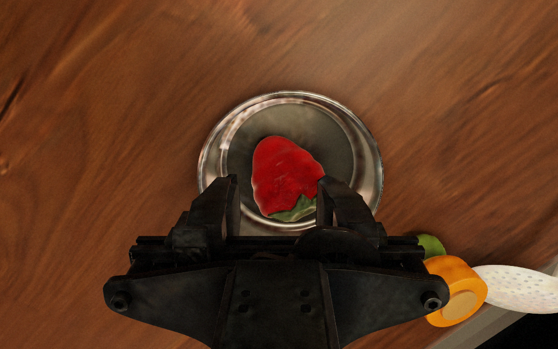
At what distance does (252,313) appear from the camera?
0.298ft

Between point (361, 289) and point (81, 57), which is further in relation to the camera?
point (81, 57)

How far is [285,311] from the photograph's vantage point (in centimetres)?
9.1

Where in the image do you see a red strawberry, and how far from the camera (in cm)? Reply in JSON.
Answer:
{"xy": [277, 160], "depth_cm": 19.1}

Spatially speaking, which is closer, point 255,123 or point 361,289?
point 361,289

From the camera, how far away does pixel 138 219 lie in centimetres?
24.1

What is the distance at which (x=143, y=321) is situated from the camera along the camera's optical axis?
117mm

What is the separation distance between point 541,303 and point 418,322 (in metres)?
0.075

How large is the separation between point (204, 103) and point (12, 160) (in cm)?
12.0

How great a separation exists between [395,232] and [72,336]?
0.774 ft

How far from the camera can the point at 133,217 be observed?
24.1 cm

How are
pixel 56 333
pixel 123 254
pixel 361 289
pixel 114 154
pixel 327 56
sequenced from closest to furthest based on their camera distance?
pixel 361 289 < pixel 327 56 < pixel 114 154 < pixel 123 254 < pixel 56 333

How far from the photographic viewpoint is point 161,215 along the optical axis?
0.240 meters

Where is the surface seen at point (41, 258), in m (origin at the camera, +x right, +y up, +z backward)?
(-0.154, -0.054, -0.253)

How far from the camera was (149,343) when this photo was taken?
27.6 centimetres

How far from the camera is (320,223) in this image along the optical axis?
164mm

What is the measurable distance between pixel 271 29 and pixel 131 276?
142 mm

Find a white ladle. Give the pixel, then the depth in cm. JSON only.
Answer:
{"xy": [500, 285], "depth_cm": 22.6}

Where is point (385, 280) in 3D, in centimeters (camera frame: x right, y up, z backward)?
(3.1, -3.1, -11.0)
